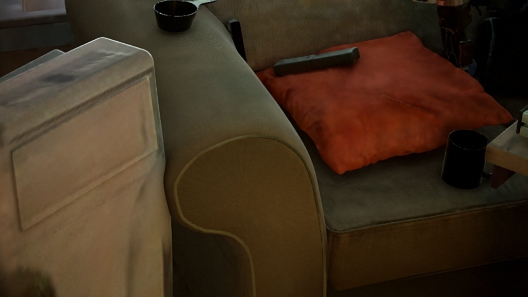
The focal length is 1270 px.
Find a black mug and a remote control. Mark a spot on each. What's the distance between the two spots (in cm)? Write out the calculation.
Black mug: at (468, 169), depth ≈ 253.2 cm
Remote control: at (293, 63), depth ≈ 273.0 cm
Gap in the image plane ≈ 41.2 cm
Depth gap = 273.0 − 253.2 = 19.8 cm
Distance = √(gap in the image plane² + depth gap²) = √(41.2² + 19.8²) = 45.7 cm
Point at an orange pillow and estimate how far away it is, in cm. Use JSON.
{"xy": [419, 92], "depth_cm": 262.6}
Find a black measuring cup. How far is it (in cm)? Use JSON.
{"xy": [177, 12], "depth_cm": 257.1}
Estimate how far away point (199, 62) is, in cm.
240.6
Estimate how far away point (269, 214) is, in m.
2.318
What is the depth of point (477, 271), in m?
2.594
